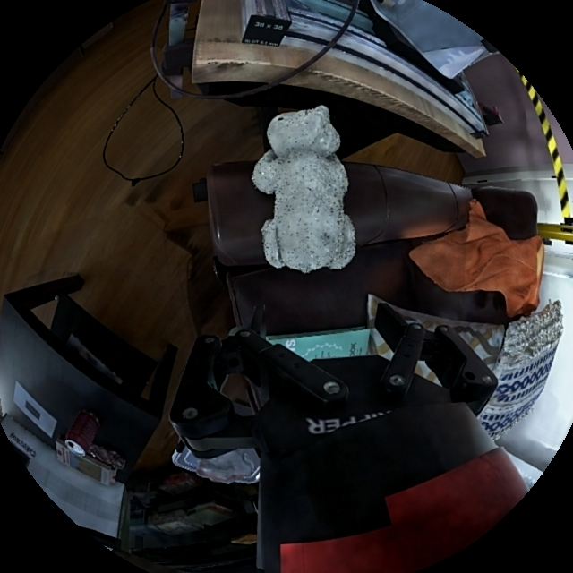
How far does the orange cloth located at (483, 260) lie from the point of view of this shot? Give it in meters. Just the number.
0.375

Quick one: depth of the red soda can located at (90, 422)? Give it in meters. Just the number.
0.305

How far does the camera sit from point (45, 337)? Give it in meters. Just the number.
0.286

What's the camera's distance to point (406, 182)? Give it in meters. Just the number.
0.304

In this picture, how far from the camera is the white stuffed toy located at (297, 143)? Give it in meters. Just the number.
0.167

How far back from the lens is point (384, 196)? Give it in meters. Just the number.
0.284

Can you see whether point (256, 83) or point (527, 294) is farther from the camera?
point (527, 294)

